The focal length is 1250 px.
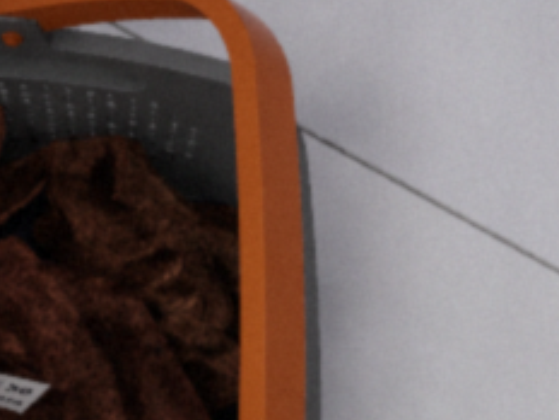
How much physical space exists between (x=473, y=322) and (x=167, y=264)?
19.6 cm

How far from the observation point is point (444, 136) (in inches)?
29.11

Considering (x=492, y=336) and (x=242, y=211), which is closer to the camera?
(x=242, y=211)

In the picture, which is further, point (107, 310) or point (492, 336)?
point (492, 336)

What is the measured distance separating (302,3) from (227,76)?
210mm

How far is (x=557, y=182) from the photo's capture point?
0.74 m

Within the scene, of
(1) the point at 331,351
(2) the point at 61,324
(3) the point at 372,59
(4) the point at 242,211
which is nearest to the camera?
(4) the point at 242,211

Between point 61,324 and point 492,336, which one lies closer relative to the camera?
point 61,324

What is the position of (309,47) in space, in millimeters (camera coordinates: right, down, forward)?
(18, -96, 742)

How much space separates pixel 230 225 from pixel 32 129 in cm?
11.4

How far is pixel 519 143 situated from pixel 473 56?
60 millimetres

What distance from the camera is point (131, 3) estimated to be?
0.49 meters

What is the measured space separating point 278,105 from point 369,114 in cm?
28.9

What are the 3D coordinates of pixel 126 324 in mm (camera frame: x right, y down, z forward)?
(-72, 54, 593)

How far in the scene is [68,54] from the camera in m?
0.55

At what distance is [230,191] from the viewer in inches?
26.52

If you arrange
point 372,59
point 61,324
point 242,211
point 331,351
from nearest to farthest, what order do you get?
point 242,211, point 61,324, point 331,351, point 372,59

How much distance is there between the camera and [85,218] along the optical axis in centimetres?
62.8

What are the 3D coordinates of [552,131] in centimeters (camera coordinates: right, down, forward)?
(16.5, -4.7, 74.9)

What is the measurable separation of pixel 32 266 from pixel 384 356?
21.7cm

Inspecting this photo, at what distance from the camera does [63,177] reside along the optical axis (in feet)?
2.07

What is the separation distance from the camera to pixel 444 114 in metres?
0.74

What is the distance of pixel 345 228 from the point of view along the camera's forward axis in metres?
0.72
